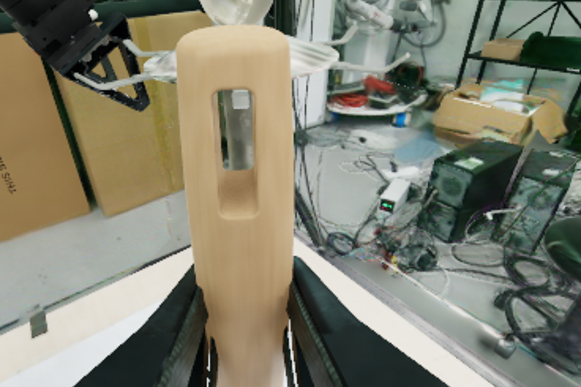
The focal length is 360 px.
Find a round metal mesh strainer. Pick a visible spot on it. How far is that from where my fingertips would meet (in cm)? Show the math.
Where the fingertips would meet: pixel (245, 279), depth ≈ 10.0 cm
Round metal mesh strainer: pixel (248, 217), depth ≈ 6.3 cm
Forward = object depth - fingertip depth = 6.3 - 10.0 = -3.7 cm
Right of the fingertips ≈ 0.0 cm
Down from the fingertips ≈ -1.9 cm
Straight-line distance = √(forward² + right² + down²) = √((-3.7)² + 0.0² + (-1.9)²) = 4.2 cm
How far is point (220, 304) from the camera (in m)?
0.08
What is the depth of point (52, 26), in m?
0.27
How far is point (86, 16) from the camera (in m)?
0.28
